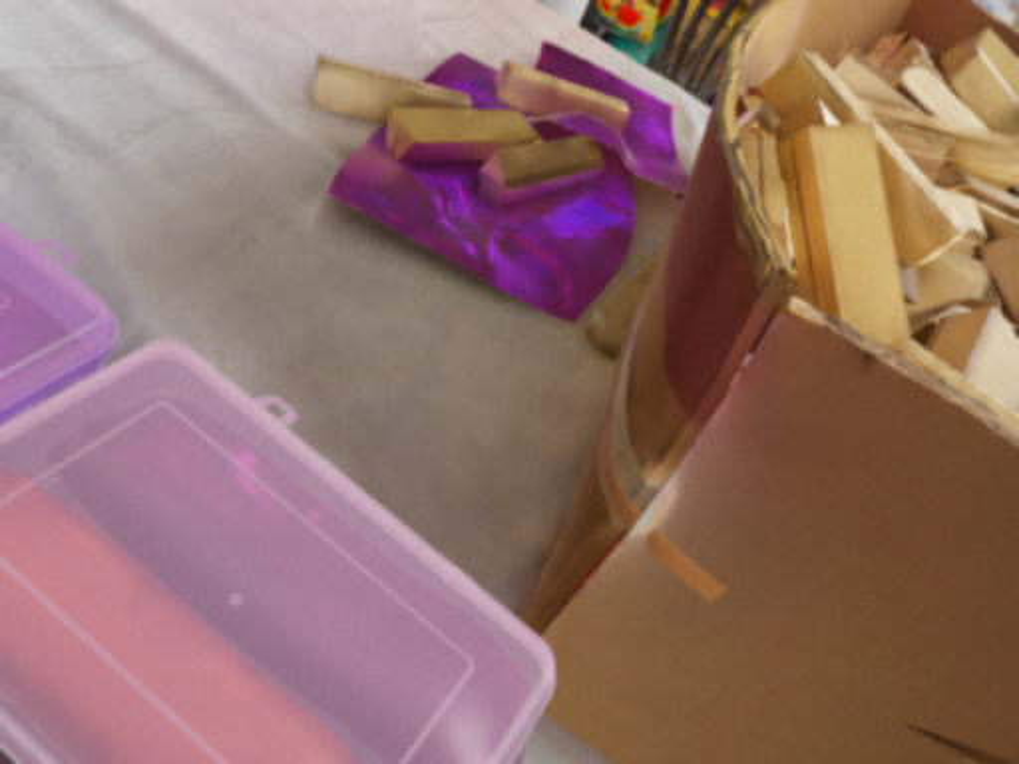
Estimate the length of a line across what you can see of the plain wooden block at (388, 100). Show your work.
True size: about 3.2 cm
Endpoints: (383, 122), (395, 73)
Size in the image = sqrt((395 - 383)^2 + (122 - 73)^2) = 50 px
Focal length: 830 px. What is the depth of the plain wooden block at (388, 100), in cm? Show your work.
Depth = focal length * true size / size in the image = 830 * 3.2 / 50 = 53.1 cm
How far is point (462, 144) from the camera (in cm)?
48.8
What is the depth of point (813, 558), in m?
0.221
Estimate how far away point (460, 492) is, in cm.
34.6
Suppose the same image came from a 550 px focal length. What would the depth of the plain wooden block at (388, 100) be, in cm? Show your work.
Depth = focal length * true size / size in the image = 550 * 3.2 / 50 = 35.2 cm
